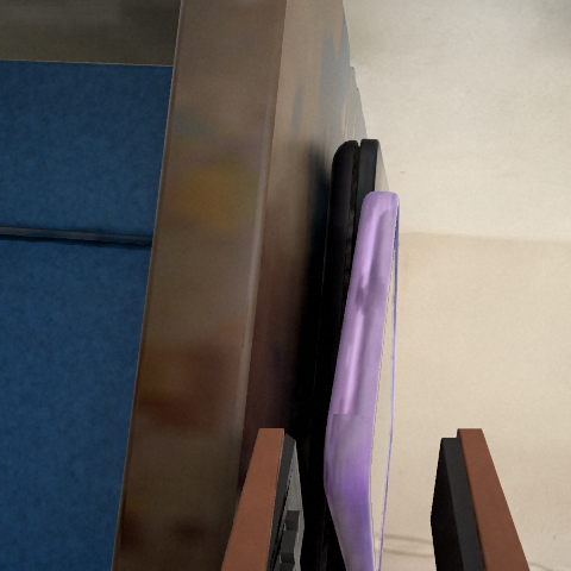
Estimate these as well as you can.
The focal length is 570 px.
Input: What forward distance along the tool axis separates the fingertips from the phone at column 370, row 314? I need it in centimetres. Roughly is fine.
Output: That'd be 3 cm.
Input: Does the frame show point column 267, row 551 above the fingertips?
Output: No.
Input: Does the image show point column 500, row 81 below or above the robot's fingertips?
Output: Point column 500, row 81 appears above the robot's fingertips in the image.
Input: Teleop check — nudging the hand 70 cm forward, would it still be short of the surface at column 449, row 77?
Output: No.
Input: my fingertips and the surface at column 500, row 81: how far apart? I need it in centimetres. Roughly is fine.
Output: I'd put it at 29 cm.
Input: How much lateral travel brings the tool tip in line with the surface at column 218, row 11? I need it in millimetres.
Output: It's 33 mm to the left.
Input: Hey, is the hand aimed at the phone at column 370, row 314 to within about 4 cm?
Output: Yes.
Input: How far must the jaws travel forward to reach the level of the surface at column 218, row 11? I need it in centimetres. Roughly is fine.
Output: About 7 cm, forward only.
